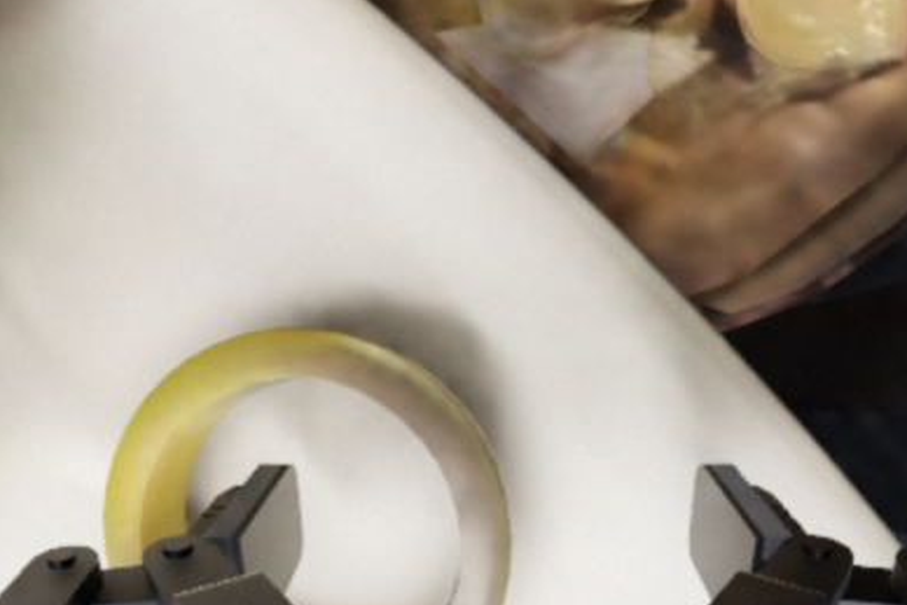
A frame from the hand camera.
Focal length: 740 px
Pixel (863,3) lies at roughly 15 inches from the camera.
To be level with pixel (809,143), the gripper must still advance 13 inches.
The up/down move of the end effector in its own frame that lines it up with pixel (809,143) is 4 inches up.
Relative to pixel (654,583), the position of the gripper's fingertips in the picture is higher.
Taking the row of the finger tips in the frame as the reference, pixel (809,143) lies above it.
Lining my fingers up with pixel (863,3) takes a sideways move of 10 inches to the right.
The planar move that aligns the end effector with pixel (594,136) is 3 inches to the right and 4 inches up.
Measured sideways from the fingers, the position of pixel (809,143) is 8 inches to the right.
